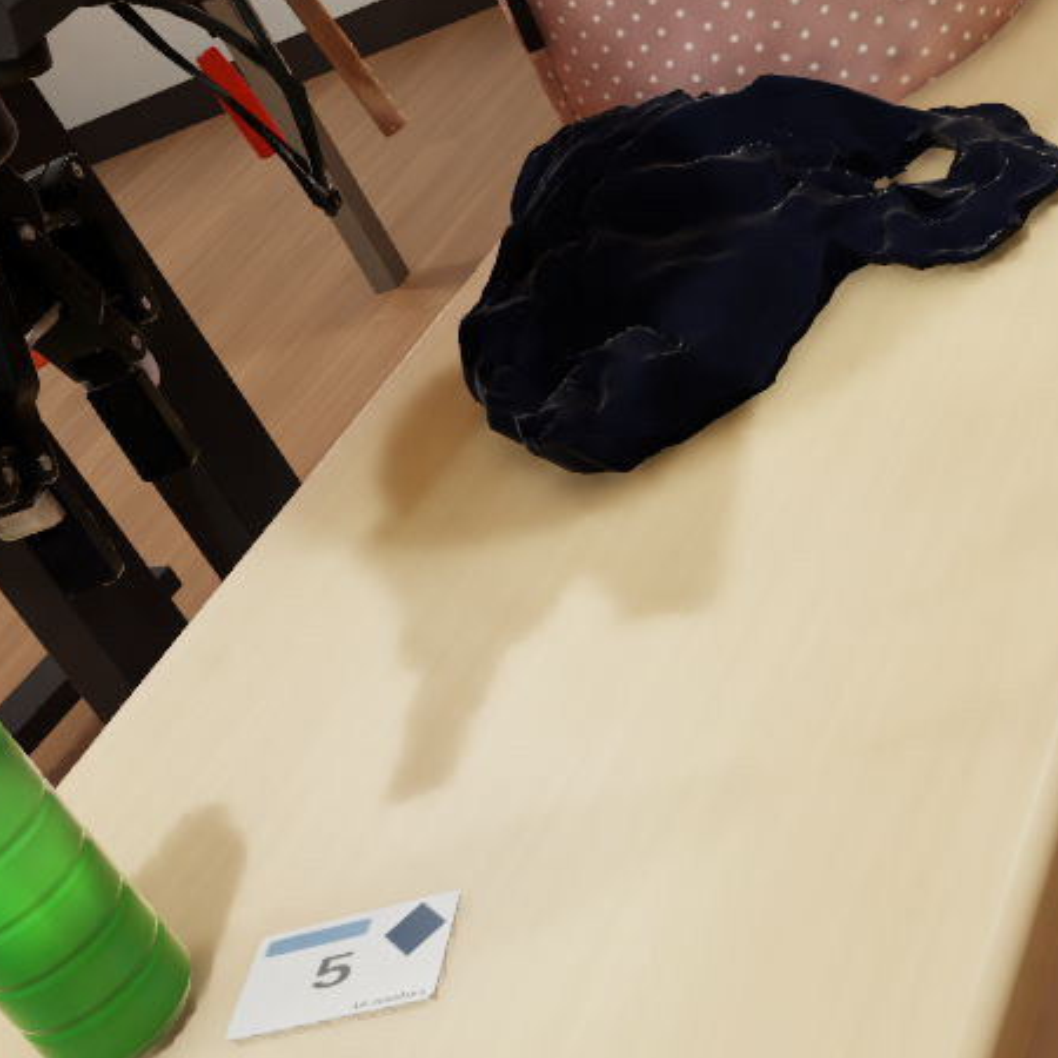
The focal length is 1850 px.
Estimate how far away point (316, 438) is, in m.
2.353
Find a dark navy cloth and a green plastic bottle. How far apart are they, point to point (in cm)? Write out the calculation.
Dark navy cloth: pixel (706, 231), depth ~ 91.3 cm
Green plastic bottle: pixel (71, 953), depth ~ 62.6 cm
Difference across the image ~ 37.9 cm
Depth difference = 91.3 - 62.6 = 28.7 cm
Straight-line distance = sqrt(difference across the image**2 + depth difference**2) = sqrt(37.9**2 + 28.7**2) = 47.5 cm
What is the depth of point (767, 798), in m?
0.601
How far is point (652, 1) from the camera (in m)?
1.046
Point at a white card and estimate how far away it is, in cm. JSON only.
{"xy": [377, 972], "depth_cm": 62.4}
